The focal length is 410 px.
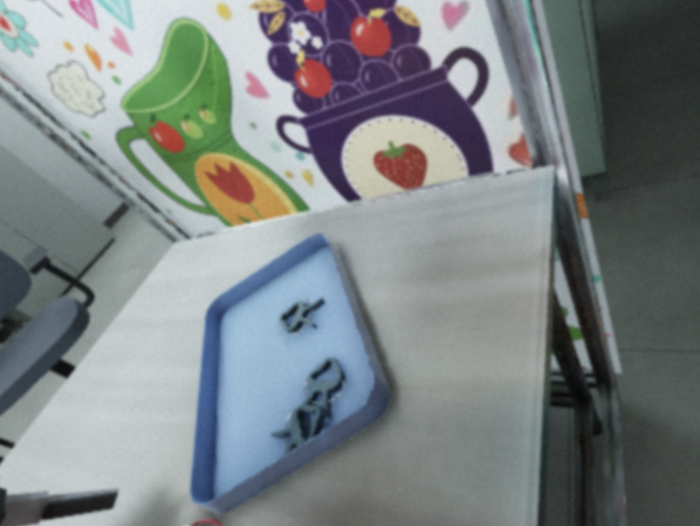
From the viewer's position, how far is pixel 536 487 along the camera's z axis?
0.243 metres

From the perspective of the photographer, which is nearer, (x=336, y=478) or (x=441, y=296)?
(x=336, y=478)

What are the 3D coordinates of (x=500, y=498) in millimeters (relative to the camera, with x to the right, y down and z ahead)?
(98, 149, 250)

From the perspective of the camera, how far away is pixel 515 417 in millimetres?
275

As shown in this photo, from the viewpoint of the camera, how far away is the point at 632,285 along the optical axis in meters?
1.031

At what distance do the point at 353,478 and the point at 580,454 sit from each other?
0.630 meters

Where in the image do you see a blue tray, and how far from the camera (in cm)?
(252, 372), 45.6 cm

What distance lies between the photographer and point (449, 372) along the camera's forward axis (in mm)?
326

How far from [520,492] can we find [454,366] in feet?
0.335

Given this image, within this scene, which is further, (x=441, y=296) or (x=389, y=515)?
(x=441, y=296)

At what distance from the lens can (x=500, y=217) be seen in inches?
16.07

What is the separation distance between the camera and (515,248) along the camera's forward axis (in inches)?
14.60

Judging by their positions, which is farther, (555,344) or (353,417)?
(555,344)

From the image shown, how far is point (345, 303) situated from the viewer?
17.66 inches

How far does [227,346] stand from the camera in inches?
20.25

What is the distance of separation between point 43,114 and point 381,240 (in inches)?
25.44

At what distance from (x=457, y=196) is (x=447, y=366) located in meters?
0.221

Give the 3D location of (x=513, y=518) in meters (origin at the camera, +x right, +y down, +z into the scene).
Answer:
(0.103, 0.155, 0.240)
